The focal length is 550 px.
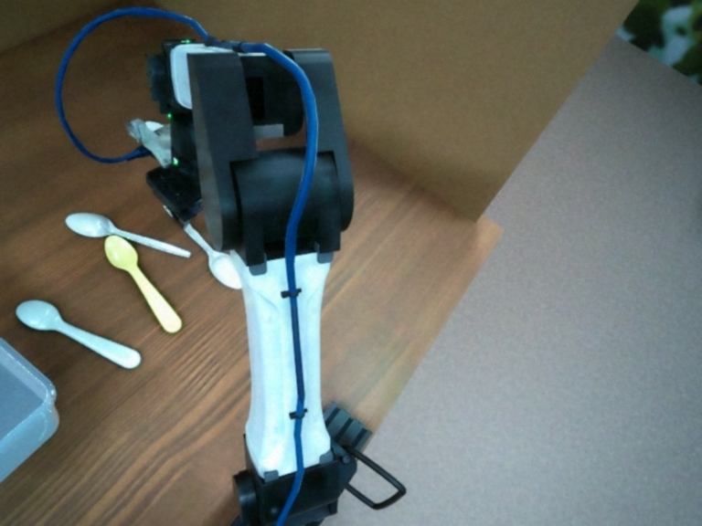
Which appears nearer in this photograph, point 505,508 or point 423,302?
point 423,302

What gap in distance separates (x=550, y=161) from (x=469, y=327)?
0.925 metres

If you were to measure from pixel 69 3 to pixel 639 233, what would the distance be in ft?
6.650

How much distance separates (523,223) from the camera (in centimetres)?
201.0

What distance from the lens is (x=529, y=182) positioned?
84.22 inches

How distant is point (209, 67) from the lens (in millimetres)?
334

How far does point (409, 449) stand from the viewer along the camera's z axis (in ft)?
4.766

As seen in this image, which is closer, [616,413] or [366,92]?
[366,92]

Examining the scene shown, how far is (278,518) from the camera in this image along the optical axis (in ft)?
1.518

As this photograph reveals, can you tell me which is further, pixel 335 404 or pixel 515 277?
pixel 515 277

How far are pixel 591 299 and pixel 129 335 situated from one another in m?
1.640

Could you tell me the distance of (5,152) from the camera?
2.524 ft

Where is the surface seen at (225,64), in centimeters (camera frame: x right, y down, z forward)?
(-7.7, -12.2, 33.7)

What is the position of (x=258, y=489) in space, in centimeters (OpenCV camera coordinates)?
(-7.8, 19.0, 46.3)

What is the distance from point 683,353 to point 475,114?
60.01 inches

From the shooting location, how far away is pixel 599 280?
1951 millimetres

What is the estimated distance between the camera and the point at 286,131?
0.396 metres
